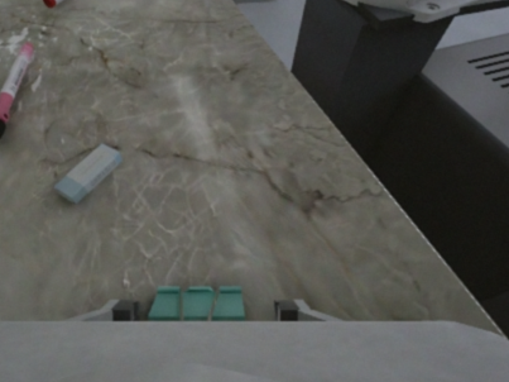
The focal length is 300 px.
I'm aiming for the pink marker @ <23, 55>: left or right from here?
Left.
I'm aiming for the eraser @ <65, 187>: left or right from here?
Left.
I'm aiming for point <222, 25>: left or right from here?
Right.
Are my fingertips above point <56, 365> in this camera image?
Yes.
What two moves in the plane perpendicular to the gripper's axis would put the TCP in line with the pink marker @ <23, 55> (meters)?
0.194 m to the left / 0.203 m up.
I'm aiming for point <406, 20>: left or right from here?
Right.
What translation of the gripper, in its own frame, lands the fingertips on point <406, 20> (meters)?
0.227 m to the right / 0.265 m up / 0.202 m forward.
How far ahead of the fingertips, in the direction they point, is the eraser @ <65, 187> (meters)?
0.059 m.
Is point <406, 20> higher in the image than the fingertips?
Yes.
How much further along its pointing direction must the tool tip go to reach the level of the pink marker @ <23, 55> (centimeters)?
15.2 cm.
